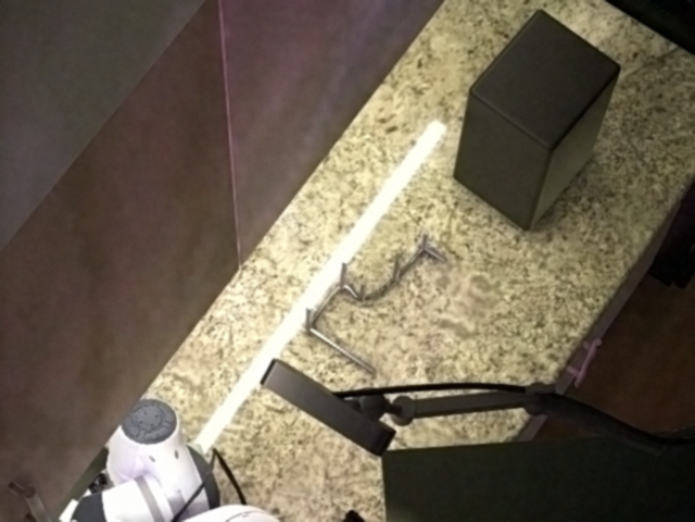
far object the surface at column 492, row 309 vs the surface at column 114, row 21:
The surface at column 492, row 309
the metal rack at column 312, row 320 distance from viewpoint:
2.76 m
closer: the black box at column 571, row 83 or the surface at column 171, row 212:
The surface at column 171, row 212
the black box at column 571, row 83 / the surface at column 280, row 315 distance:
0.53 m
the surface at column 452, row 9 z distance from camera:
2.95 m
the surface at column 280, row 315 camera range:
2.77 m
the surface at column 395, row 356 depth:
2.75 m
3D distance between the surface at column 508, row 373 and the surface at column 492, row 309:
0.10 m
